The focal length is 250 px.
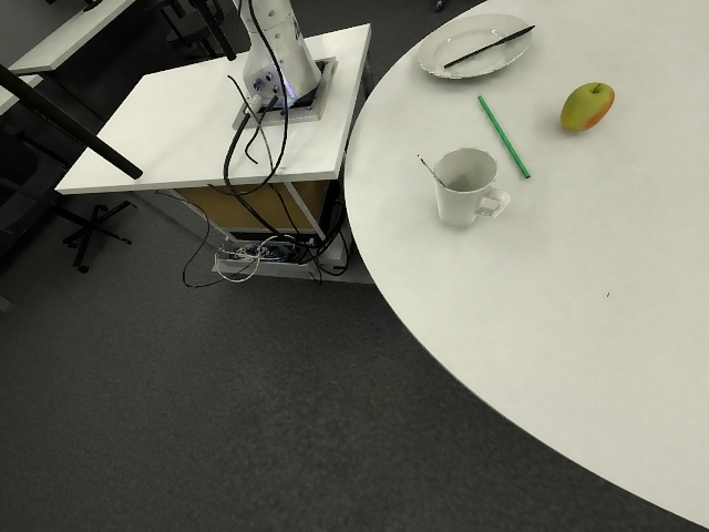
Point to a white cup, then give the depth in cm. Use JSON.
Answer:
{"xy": [473, 173], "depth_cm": 41.0}

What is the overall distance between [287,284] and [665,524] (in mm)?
1530

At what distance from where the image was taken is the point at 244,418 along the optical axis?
1.121m

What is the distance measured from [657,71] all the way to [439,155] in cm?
42.9

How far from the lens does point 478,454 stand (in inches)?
34.41

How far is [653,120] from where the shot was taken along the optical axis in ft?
1.458

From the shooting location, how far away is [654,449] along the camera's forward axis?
0.280 m

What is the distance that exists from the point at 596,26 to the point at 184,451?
1977 millimetres

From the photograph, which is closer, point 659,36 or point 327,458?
point 659,36

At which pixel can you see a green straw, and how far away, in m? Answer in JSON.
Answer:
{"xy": [510, 147], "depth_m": 0.486}

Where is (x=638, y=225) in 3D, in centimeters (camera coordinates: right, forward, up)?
(42.6, 37.9, 6.1)

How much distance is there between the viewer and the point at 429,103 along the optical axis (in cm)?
60.7

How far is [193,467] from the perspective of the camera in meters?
1.089

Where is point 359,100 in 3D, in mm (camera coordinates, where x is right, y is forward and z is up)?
(37, 1890, 1240)

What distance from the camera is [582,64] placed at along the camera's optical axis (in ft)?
1.766

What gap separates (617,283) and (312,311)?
3.566 feet

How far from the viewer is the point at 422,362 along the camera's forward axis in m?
1.037

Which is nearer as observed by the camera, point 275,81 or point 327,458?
point 275,81

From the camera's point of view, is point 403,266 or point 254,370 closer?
point 403,266

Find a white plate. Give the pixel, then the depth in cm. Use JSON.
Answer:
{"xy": [486, 29], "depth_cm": 64.4}
